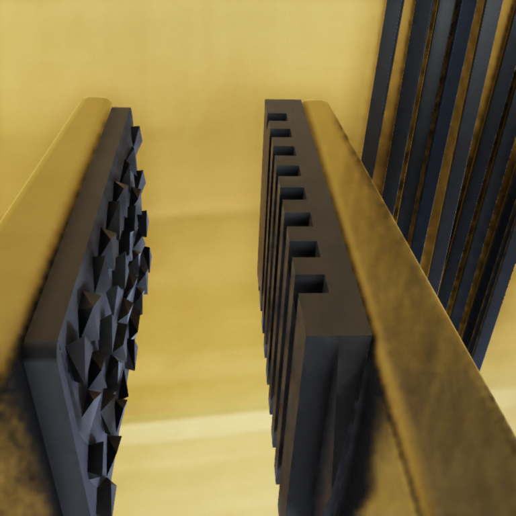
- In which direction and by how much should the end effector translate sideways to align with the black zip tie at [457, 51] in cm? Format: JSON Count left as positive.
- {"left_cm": -4.2}
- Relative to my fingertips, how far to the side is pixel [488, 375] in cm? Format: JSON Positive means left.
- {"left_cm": -6.7}
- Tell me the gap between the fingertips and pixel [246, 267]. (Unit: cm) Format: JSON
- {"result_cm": 5.6}
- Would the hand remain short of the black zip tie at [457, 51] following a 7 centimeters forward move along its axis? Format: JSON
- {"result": false}
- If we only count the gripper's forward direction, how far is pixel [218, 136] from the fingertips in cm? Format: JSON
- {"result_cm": 3.9}
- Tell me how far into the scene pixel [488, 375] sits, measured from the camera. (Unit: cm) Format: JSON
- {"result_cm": 15.2}
